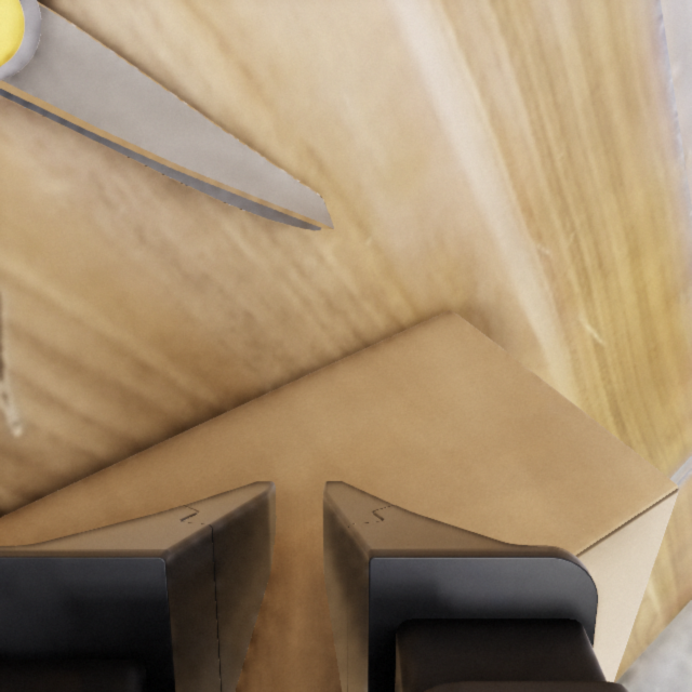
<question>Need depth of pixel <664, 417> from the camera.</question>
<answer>41.7 centimetres</answer>
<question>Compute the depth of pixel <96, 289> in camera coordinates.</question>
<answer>18.0 centimetres</answer>
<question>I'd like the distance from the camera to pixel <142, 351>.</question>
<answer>19.7 centimetres</answer>
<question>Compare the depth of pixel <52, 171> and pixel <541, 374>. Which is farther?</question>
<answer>pixel <541, 374></answer>
